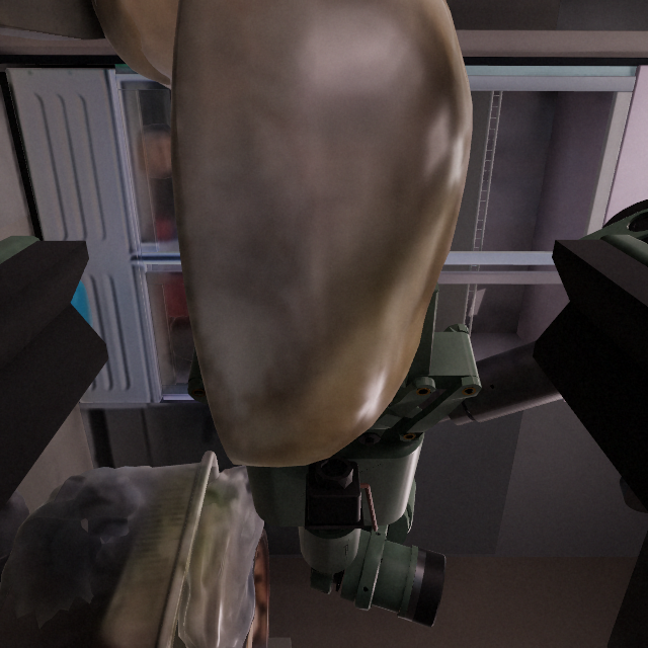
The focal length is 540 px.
[INFO] real distance the spot at pixel (269, 354) to the spot at pixel (225, 361) (millimetres): 9
[INFO] camera range to the spot at pixel (340, 303) (millimetres): 105
[INFO] depth to the spot at pixel (369, 460) (millimetres): 269
[INFO] measured depth of the spot at pixel (577, 319) (millimetres): 86
